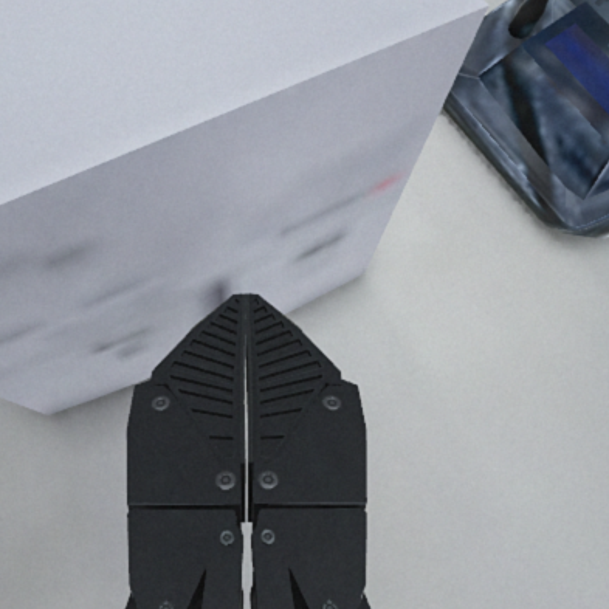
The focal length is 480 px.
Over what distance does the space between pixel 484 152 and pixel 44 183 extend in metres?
0.38

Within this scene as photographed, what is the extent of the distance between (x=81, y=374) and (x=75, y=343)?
5.1cm

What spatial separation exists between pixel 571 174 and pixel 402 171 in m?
0.22

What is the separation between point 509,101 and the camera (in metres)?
0.41

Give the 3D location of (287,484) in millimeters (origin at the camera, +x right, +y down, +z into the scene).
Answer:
(-4, 39, 107)

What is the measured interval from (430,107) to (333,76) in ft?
0.22

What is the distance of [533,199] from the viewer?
1.301 feet

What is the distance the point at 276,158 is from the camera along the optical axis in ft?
0.55

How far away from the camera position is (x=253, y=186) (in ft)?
0.57

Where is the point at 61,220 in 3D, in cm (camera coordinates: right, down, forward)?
(-7.2, -2.5, 13.1)

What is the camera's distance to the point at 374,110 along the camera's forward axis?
17.6cm

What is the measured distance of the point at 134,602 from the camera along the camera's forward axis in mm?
88

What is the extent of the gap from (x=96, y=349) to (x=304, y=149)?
0.473 feet

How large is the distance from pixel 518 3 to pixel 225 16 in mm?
398

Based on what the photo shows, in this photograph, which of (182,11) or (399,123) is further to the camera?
(399,123)

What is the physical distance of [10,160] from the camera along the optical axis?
0.12m

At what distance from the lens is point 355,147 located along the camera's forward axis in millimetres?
193

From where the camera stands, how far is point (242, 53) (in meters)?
0.14

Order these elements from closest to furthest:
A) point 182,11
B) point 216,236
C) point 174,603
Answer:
point 174,603
point 182,11
point 216,236

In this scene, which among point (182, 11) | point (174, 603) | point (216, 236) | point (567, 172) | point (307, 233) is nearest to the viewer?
point (174, 603)

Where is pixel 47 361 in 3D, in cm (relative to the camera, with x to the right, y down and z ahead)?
(-12.3, 2.7, 21.5)

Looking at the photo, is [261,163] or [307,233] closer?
[261,163]

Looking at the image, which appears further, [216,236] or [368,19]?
[216,236]
